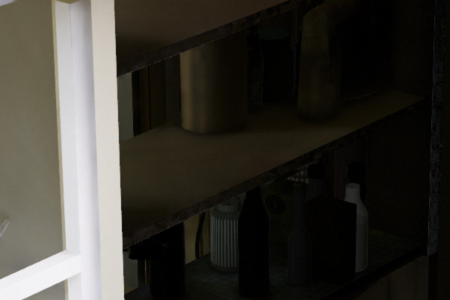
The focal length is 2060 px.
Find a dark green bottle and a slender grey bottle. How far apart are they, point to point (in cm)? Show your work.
Dark green bottle: at (259, 227), depth ≈ 370.2 cm
Slender grey bottle: at (297, 265), depth ≈ 379.3 cm
Gap across the image ≈ 10.3 cm
Depth gap = 379.3 − 370.2 = 9.1 cm
Total distance = √(gap across the image² + depth gap²) = √(10.3² + 9.1²) = 13.7 cm
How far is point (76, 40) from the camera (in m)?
2.960
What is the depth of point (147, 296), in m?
3.780
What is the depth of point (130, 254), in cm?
364.8
